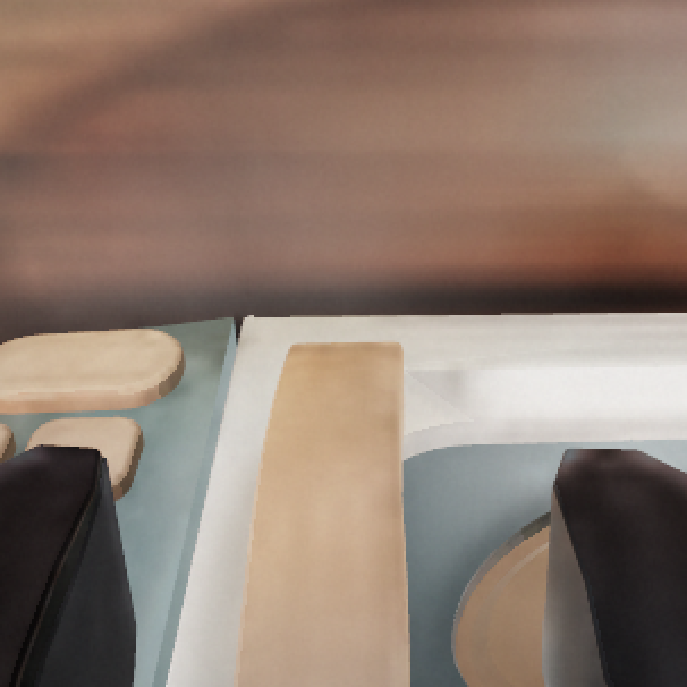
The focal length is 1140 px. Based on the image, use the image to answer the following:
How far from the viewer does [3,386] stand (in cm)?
19.2

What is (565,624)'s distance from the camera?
0.092 m

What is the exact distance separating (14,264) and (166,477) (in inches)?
2.40

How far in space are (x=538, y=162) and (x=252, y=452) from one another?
0.071 m

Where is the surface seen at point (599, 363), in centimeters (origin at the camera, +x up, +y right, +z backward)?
(-0.4, 4.4, -19.5)

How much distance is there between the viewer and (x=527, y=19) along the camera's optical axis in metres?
0.184

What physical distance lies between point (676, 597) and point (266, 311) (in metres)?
0.142

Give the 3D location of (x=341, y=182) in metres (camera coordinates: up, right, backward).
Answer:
(0.028, 0.000, -0.201)

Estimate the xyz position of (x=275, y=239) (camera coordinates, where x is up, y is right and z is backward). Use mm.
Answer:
(19, -12, -207)

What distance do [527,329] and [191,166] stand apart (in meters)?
0.066

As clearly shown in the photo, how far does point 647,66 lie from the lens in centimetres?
18.8

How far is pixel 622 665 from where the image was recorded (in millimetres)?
76

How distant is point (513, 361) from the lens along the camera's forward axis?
0.644 feet

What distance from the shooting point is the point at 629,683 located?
74mm

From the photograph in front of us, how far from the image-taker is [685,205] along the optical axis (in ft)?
0.658

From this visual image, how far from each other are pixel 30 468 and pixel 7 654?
22mm

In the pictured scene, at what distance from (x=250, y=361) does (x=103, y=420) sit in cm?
3.0

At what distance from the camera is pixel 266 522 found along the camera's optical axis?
0.137 metres
